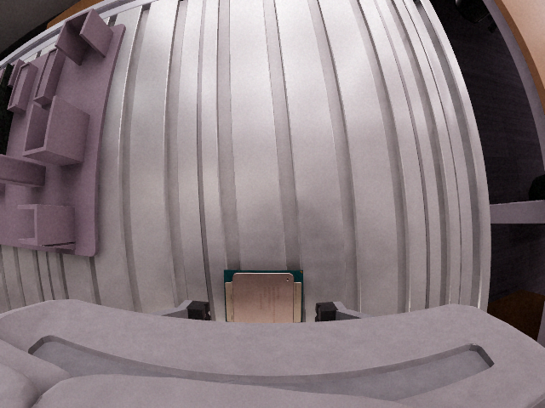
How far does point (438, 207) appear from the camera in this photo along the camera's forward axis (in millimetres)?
174

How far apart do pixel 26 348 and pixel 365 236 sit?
18.7 centimetres

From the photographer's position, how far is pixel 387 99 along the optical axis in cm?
17.4

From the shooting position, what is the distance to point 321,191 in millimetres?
168

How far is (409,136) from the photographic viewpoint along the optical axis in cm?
16.9

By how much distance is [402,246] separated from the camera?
173 millimetres

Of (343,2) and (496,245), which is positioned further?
(496,245)

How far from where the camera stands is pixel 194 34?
175 mm

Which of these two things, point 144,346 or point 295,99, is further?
point 295,99

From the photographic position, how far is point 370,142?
0.169 meters

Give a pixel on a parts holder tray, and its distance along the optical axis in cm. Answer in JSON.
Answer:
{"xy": [65, 110], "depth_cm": 13.5}

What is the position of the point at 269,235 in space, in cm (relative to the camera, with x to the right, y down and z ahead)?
(-0.2, 2.1, 16.6)

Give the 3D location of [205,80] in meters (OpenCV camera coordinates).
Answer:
(-0.050, -0.093, 0.173)

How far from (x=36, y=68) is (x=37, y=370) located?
31.6cm

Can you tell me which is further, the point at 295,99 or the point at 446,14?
the point at 446,14

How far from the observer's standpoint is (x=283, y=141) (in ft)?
0.583

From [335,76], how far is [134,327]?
0.198m

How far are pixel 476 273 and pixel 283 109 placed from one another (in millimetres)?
217
